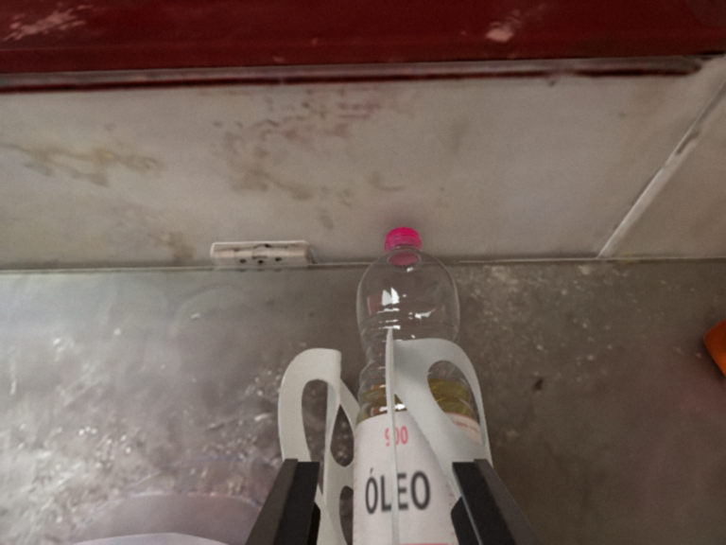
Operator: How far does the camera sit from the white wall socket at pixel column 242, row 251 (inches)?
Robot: 14
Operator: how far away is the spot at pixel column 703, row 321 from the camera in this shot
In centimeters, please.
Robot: 35
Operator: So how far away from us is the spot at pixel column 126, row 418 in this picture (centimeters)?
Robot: 31
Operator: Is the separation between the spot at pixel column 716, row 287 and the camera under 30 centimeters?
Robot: No.
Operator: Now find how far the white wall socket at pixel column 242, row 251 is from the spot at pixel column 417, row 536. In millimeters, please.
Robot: 248
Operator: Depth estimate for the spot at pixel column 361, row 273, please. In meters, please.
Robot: 0.37
